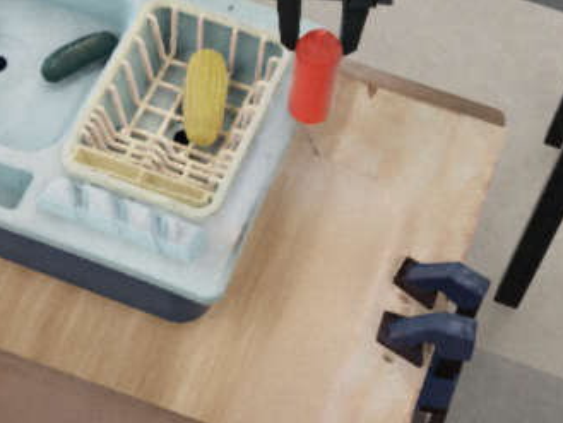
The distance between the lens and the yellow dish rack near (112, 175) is 37.7 inches.
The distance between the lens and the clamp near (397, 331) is 39.0 inches.
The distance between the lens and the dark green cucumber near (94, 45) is 41.8 inches.
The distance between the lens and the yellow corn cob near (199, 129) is 39.9 inches.
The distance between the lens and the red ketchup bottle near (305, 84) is 37.1 inches.
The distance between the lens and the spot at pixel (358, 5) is 36.0 inches.
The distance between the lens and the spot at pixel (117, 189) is 37.5 inches.
